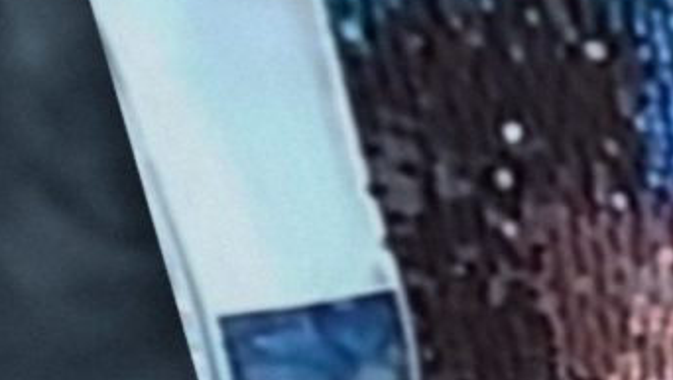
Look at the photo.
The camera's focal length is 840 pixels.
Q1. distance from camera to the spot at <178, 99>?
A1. Approx. 0.131 m.

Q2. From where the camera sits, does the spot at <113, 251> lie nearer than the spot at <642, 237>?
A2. No.

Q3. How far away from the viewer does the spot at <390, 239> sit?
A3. Approx. 0.132 m.

